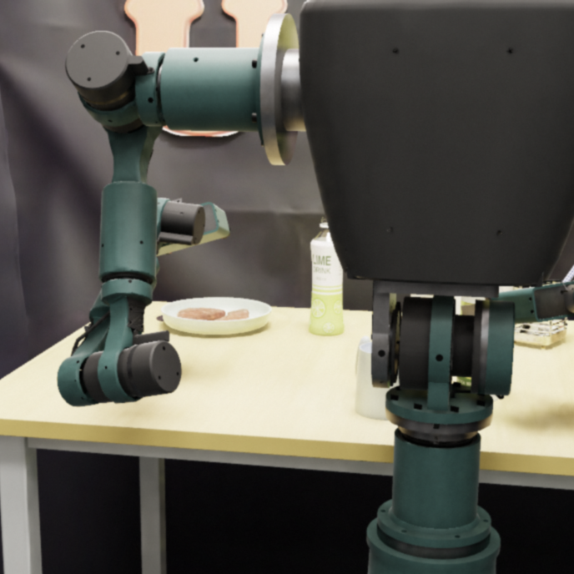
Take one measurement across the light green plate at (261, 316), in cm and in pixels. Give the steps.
True size ≈ 19.8 cm
Opposite edges: (162, 315), (270, 315)
Size in pixels = 270 − 162 = 108 px
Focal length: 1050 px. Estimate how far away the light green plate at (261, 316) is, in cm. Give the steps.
Depth = focal length × true size ÷ size in pixels = 1050 × 19.8 ÷ 108 = 192.5 cm
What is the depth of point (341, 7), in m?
1.079
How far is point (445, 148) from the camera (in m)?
1.082
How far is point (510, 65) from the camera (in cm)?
105.1
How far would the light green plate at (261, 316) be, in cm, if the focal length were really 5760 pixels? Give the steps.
Depth = focal length × true size ÷ size in pixels = 5760 × 19.8 ÷ 108 = 1056.0 cm
